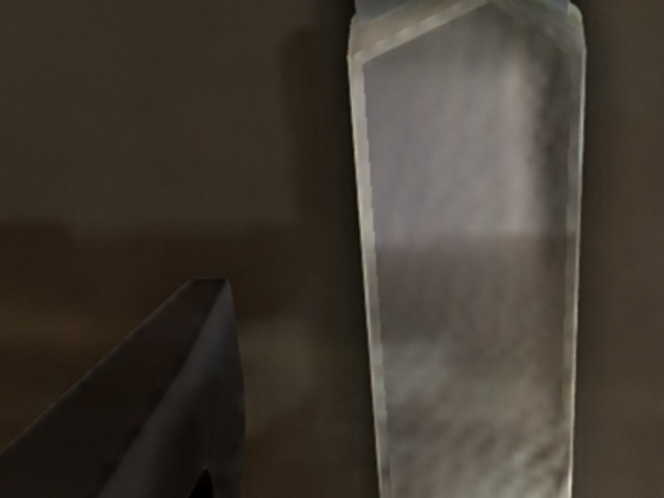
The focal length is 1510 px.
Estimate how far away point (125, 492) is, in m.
0.08
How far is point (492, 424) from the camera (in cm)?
13.8
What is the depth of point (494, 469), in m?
0.14
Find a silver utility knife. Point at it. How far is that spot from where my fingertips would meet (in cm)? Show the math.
Where the fingertips would meet: pixel (498, 335), depth ~ 11.8 cm
Silver utility knife: pixel (456, 482), depth ~ 14.3 cm
Forward = object depth - fingertip depth = 14.3 - 11.8 = 2.5 cm
Right of the fingertips ~ -0.3 cm
Down from the fingertips ~ 1.8 cm
Total distance = sqrt(forward**2 + right**2 + down**2) = sqrt(2.5**2 + (-0.3)**2 + 1.8**2) = 3.1 cm
